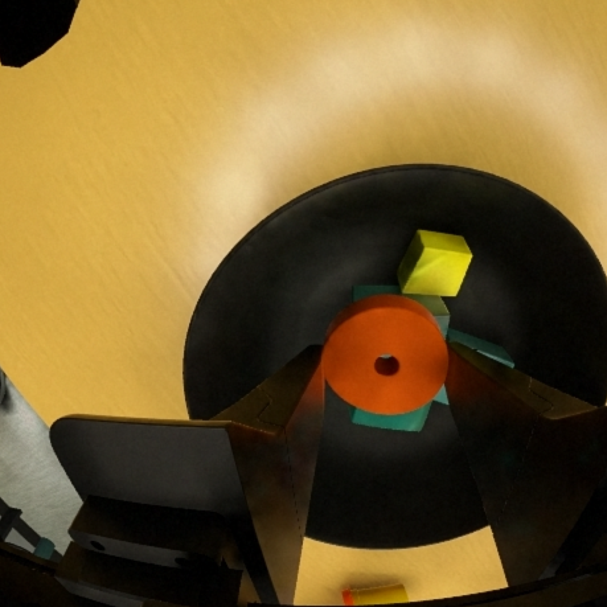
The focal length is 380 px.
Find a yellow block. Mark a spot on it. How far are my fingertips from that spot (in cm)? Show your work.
Where the fingertips would meet: at (377, 359), depth ≈ 11.5 cm
Yellow block: at (439, 263), depth ≈ 15.0 cm
Forward = object depth - fingertip depth = 15.0 - 11.5 = 3.5 cm
Right of the fingertips ≈ 2.9 cm
Down from the fingertips ≈ -3.8 cm
Straight-line distance = √(forward² + right² + down²) = √(3.5² + 2.9² + (-3.8)²) = 5.9 cm
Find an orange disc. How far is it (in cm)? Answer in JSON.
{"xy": [405, 325], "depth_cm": 10.2}
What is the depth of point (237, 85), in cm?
13.8
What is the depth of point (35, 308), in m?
0.180
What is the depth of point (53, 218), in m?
0.158
